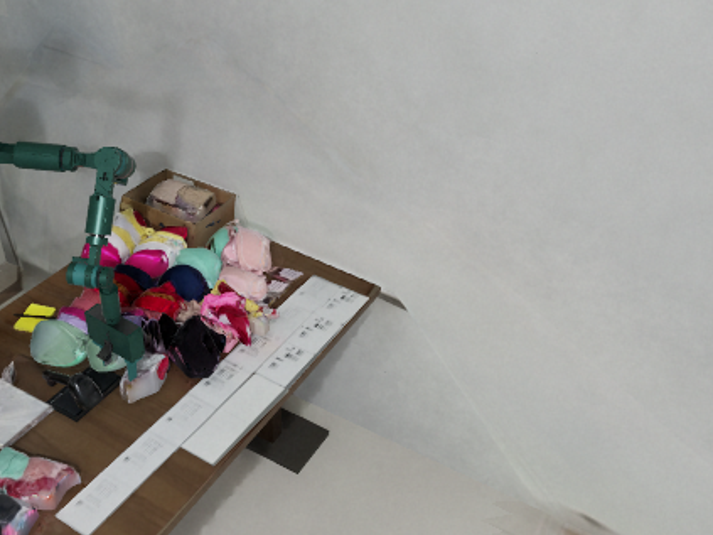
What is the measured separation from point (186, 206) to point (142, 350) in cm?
73.7

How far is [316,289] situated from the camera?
8.442 feet

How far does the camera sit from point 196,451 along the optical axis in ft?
6.779

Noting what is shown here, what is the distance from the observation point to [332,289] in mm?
2576

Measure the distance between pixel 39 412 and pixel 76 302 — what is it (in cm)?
34.7

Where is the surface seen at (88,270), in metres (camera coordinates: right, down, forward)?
(-0.622, 0.007, 1.919)

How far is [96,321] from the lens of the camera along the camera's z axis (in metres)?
2.030

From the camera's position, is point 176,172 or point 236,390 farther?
point 176,172

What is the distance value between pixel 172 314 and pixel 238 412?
38.3 centimetres

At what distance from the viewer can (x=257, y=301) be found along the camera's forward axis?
2.504m

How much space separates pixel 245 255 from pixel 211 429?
0.652m

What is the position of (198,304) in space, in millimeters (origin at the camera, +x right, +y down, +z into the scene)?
(-455, 105, 2366)

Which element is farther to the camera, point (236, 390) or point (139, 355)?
point (236, 390)

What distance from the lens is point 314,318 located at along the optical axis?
2.469 m

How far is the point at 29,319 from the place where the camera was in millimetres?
2403

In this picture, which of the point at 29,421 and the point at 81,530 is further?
the point at 29,421

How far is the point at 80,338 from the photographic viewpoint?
88.55 inches
